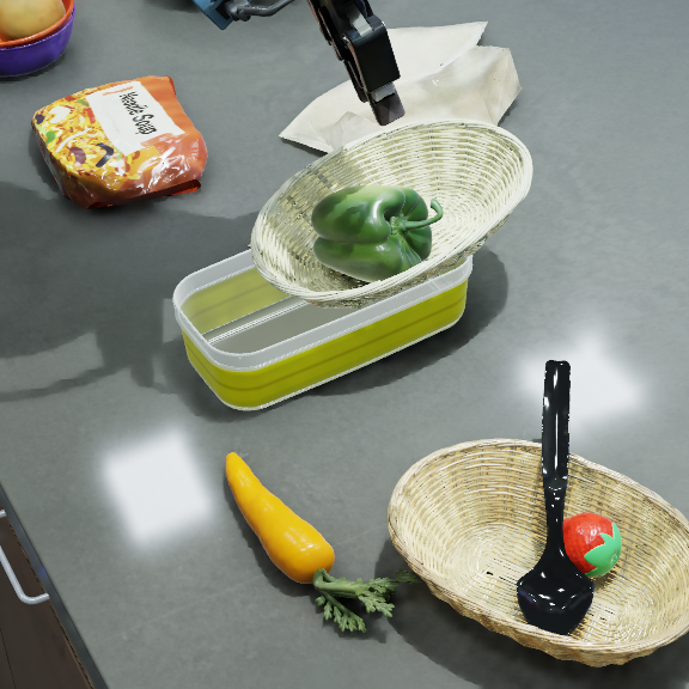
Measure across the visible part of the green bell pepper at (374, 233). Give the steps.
True size ≈ 8.9 cm
Opposite edges: (317, 233), (431, 233)
Size in the image = 431 - 317 = 114 px
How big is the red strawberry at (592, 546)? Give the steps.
True size ≈ 4.4 cm
Opposite edges: (592, 513), (592, 577)
Size in the image = 577 - 513 = 64 px
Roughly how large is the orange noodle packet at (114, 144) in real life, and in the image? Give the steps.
True size ≈ 13.9 cm
Opposite edges: (44, 157), (195, 129)
Size in the image = sqrt((195 - 44)^2 + (157 - 129)^2) = 154 px
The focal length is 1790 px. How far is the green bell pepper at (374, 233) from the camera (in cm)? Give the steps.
Depth = focal length * true size / size in the image = 1790 * 8.9 / 114 = 139.7 cm
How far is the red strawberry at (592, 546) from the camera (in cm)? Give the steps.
Depth = focal length * true size / size in the image = 1790 * 4.4 / 64 = 123.1 cm
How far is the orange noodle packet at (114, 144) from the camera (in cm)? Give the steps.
Depth = focal length * true size / size in the image = 1790 * 13.9 / 154 = 161.6 cm
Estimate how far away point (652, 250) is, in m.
1.50
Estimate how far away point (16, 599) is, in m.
1.67
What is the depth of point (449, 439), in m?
1.35
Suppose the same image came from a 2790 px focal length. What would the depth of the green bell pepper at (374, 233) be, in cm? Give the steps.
Depth = focal length * true size / size in the image = 2790 * 8.9 / 114 = 217.8 cm
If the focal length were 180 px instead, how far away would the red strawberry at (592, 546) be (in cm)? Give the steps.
Depth = focal length * true size / size in the image = 180 * 4.4 / 64 = 12.4 cm
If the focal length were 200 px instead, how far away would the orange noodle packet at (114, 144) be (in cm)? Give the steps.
Depth = focal length * true size / size in the image = 200 * 13.9 / 154 = 18.1 cm
